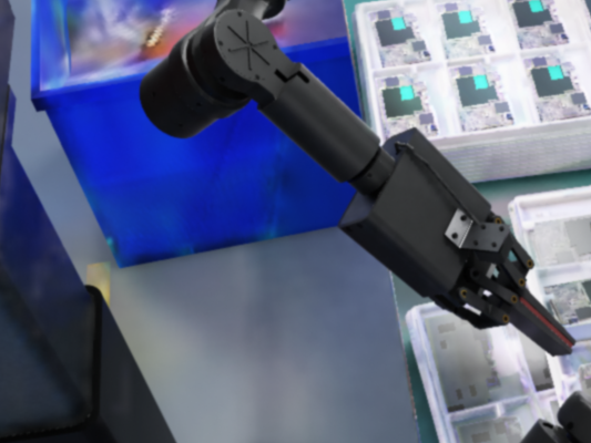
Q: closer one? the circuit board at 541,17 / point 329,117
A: point 329,117
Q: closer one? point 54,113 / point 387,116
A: point 387,116
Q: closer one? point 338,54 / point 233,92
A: point 233,92
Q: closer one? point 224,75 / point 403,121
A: point 224,75
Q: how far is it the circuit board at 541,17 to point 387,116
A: 21.9 cm
